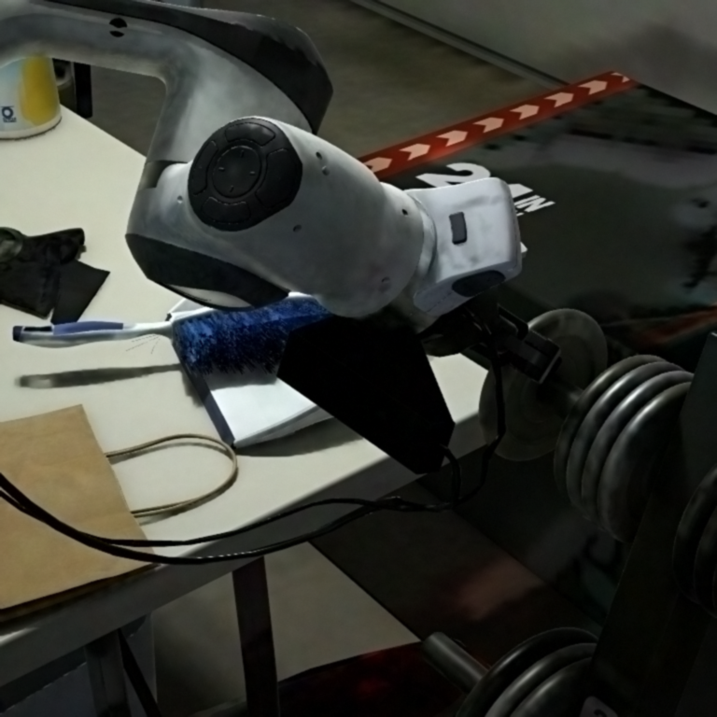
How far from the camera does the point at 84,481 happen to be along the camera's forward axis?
4.675ft

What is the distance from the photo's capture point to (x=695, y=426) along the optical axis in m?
1.117

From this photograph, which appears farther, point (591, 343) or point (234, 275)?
point (591, 343)

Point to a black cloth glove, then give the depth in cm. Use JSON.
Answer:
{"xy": [28, 284], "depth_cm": 170.9}

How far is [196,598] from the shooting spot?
8.673 ft

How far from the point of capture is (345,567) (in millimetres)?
2680

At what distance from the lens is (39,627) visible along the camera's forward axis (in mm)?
1293

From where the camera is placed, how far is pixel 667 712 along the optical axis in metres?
1.182

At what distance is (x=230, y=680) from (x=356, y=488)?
1.113 m

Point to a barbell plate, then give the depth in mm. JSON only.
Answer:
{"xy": [611, 428], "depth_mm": 1128}

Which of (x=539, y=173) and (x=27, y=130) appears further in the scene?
(x=539, y=173)

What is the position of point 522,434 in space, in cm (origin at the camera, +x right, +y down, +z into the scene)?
(12.0, 5.6, 124.8)

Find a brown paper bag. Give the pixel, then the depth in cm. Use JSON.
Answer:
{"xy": [49, 450], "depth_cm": 147.0}

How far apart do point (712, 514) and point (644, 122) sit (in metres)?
1.896

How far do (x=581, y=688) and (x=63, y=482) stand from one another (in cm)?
48.0

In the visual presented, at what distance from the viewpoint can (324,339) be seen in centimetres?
111.2

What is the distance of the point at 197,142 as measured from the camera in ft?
3.389

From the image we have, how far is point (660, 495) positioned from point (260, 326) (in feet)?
1.683

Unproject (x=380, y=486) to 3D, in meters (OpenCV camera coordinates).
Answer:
(0.019, 0.111, 1.469)

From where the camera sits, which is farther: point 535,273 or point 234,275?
point 535,273
